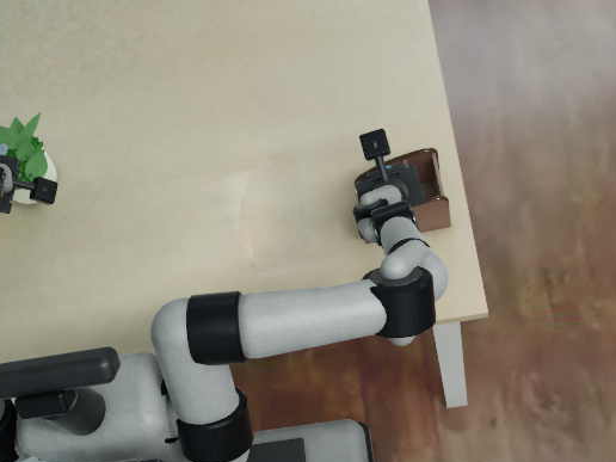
Out of the point at (273, 445) and the point at (130, 450), closest to the camera is the point at (130, 450).
Of the point at (364, 137) and the point at (322, 321), the one with the larger depth is the point at (364, 137).
The z-distance from the camera to the point at (394, 328) is 112.1 cm.
The straight-line distance between the point at (260, 327) and the point at (130, 450) is 26.4 cm.
From where the picture was taken, the point at (226, 336) is about 109.3 cm away.
The camera's distance to the point at (260, 327) comes out to 109.5 cm.
The distance of the point at (322, 321) from the point at (273, 445) is about 115.5 cm.
